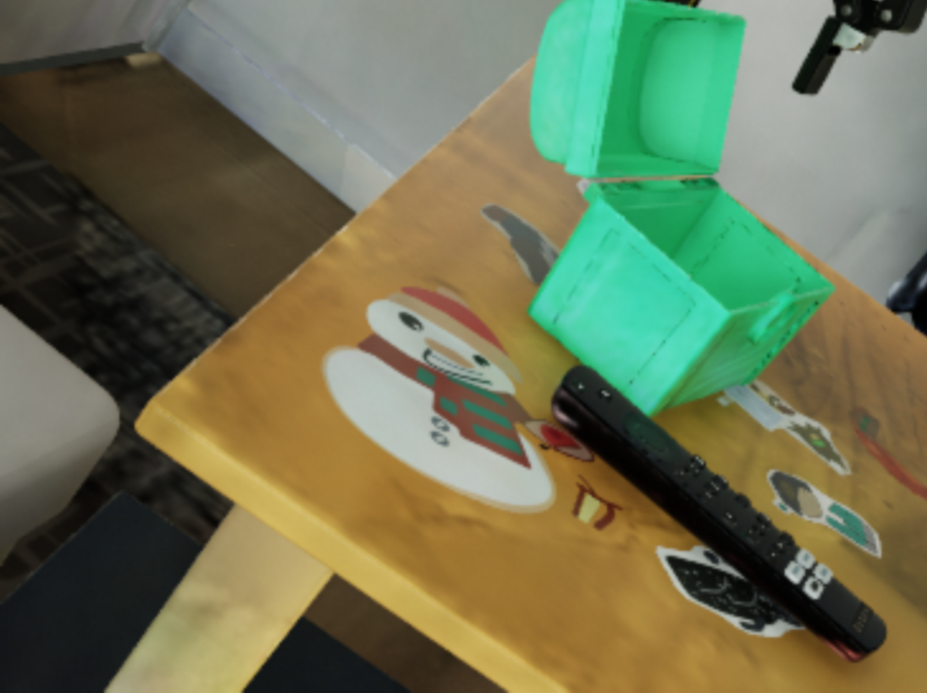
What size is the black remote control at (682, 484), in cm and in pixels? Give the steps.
Physical size ≈ 15.4 cm
Edges: (559, 382), (878, 647)
Size in pixels = √((878 - 559)² + (647 - 382)²) = 415 px
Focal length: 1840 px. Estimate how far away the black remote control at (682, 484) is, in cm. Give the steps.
Distance from the camera = focal length × physical size / size in pixels = 1840 × 15.4 / 415 = 68.3 cm
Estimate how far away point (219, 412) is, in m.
0.56
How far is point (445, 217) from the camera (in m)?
0.80
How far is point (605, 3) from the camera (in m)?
0.74
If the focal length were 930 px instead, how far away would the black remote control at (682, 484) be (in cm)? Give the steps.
Distance from the camera = focal length × physical size / size in pixels = 930 × 15.4 / 415 = 34.5 cm
